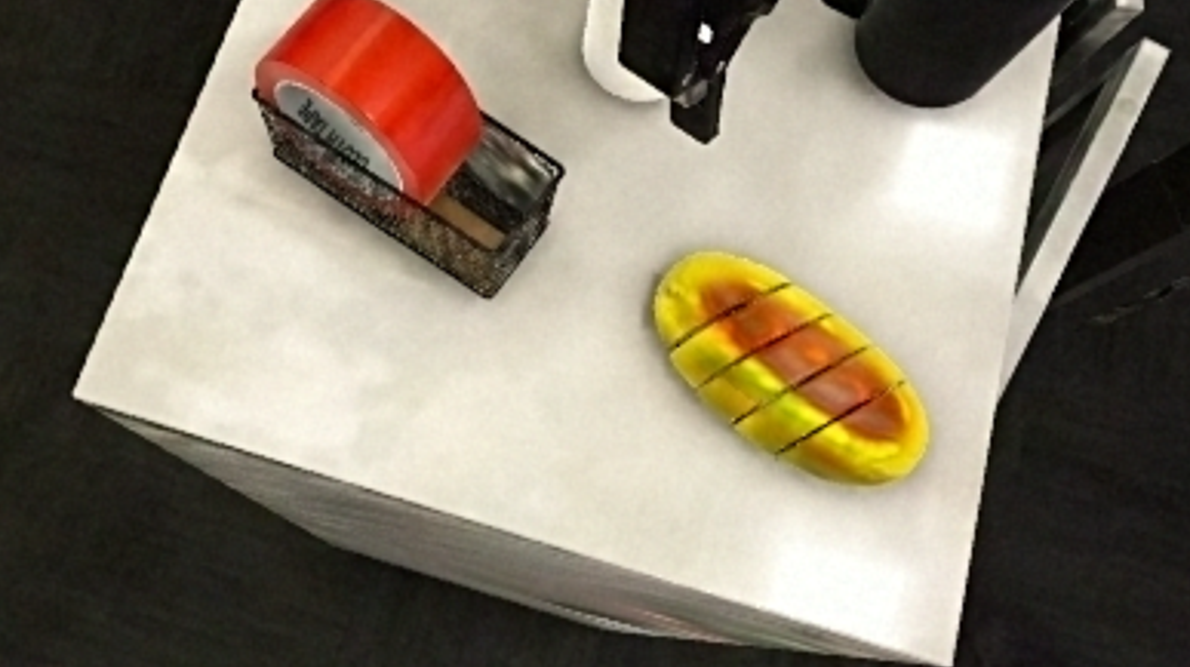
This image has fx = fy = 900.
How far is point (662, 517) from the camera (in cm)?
45.6
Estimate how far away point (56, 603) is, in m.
1.45
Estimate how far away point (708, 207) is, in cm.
49.8
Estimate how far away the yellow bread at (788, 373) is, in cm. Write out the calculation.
Actual size ≈ 15.5 cm
Endpoints: (664, 277), (912, 470)
Size in pixels = sqrt((912 - 664)^2 + (470 - 277)^2) = 314 px
Distance from the camera = focal length * actual size / size in pixels = 900 * 15.5 / 314 = 44.4 cm
